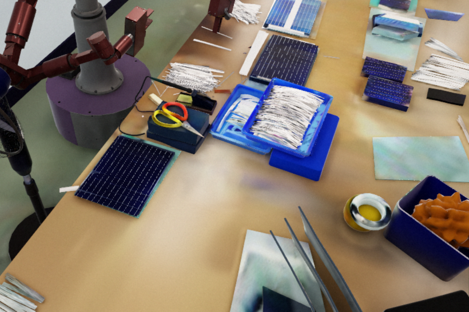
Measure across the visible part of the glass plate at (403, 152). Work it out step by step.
Physical size ≈ 34.7 cm
Edges: (374, 159), (467, 159)
Size in the image = 467 - 374 = 93 px
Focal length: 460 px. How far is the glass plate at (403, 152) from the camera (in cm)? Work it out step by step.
Distance = focal length × physical size / size in the image = 460 × 34.7 / 93 = 171.6 cm
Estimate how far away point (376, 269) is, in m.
1.319
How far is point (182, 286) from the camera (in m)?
1.244
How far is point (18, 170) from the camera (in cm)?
169.9
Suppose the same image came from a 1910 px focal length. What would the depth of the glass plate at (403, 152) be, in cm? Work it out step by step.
Distance = focal length × physical size / size in the image = 1910 × 34.7 / 93 = 712.7 cm
